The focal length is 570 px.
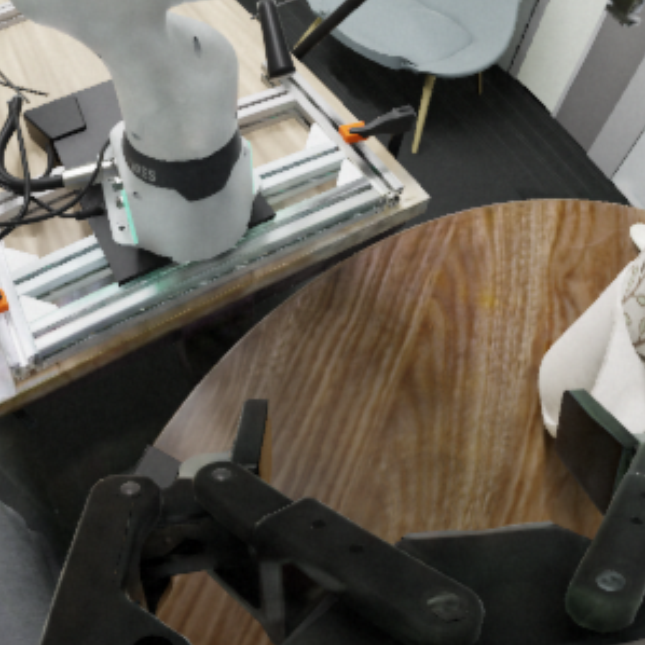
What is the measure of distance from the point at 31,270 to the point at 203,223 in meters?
0.208

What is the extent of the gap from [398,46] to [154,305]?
149.5 centimetres

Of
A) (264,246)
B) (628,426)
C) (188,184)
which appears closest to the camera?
(628,426)

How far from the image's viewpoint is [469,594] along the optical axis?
74 mm

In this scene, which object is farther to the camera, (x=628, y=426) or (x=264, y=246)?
(x=264, y=246)

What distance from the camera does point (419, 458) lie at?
0.311 metres

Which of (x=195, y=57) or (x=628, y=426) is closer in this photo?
(x=628, y=426)

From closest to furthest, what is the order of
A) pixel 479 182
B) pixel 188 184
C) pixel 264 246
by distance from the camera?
pixel 188 184 < pixel 264 246 < pixel 479 182

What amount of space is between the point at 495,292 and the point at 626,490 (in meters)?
0.289

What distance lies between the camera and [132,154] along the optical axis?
1.646 feet

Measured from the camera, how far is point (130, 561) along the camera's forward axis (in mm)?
88

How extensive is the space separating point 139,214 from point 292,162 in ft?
0.737

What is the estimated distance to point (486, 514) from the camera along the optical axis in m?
0.299

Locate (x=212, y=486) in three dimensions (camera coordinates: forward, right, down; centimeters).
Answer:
(10.9, -2.2, 3.3)

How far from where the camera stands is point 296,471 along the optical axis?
0.983 feet

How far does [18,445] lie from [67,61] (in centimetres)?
91.1

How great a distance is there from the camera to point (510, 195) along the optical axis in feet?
6.129

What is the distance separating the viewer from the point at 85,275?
24.26 inches

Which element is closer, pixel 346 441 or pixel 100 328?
pixel 346 441

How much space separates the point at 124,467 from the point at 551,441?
1.148 m

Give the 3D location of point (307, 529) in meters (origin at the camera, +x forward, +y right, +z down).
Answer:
(0.090, -0.002, 0.034)

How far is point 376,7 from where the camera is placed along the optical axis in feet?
5.875

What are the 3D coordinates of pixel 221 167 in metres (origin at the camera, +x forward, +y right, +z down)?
(0.522, -0.096, -0.146)
